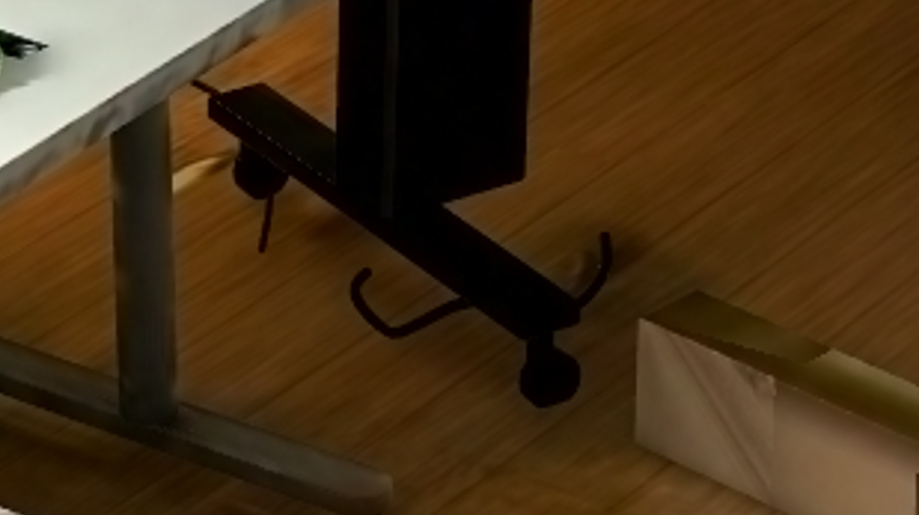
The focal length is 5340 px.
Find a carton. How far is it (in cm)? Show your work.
Pixel: (828, 456)
Endpoints: (754, 496), (824, 345)
Apparent size = sqrt((824 - 754)^2 + (496 - 345)^2) = 166 px
True size: about 16.7 cm
Distance from the camera = focal length * true size / apparent size = 5340 * 16.7 / 166 = 537.2 cm
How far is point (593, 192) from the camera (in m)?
5.978
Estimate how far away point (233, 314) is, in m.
5.729
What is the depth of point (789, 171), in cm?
601.7
